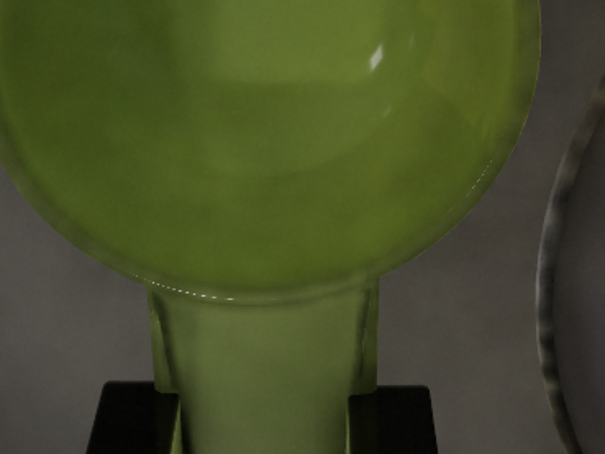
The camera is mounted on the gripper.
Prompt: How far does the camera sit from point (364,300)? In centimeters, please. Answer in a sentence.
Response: Point (364,300) has a depth from the camera of 11.9 cm.

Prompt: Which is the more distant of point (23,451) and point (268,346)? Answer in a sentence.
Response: Of point (23,451) and point (268,346), the more remote from the camera is point (23,451).

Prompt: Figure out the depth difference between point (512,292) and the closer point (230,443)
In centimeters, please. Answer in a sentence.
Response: Point (512,292) sits deeper in the scene than point (230,443), by 7.1 cm.

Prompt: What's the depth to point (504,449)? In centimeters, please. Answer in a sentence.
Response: Point (504,449) sits 20.3 cm from the camera.

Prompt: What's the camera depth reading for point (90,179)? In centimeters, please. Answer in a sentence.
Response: The range from the camera to point (90,179) is 11.9 cm.

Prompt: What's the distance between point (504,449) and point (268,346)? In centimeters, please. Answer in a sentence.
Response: The real-world distance between point (504,449) and point (268,346) is approximately 9.1 cm.

